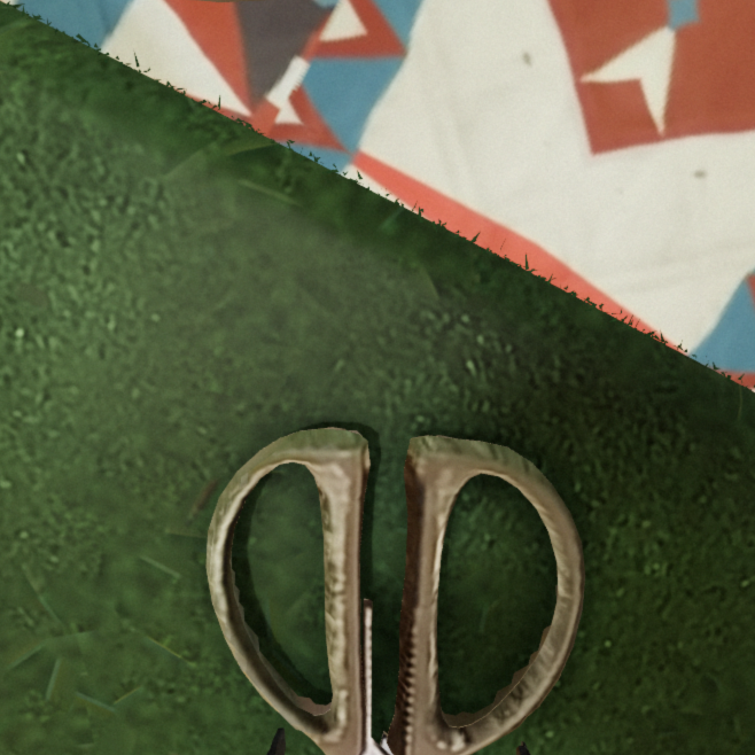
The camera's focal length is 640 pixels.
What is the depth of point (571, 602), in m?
0.178
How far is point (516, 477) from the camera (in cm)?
17.2
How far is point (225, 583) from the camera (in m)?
0.179
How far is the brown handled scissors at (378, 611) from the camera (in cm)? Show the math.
True size: about 10.3 cm
Opposite edges: (260, 694), (555, 488)
Size in pixels = sqrt((555 - 260)^2 + (694 - 488)^2) = 360 px
Depth = focal length * true size / size in pixels = 640 * 10.3 / 360 = 18.3 cm
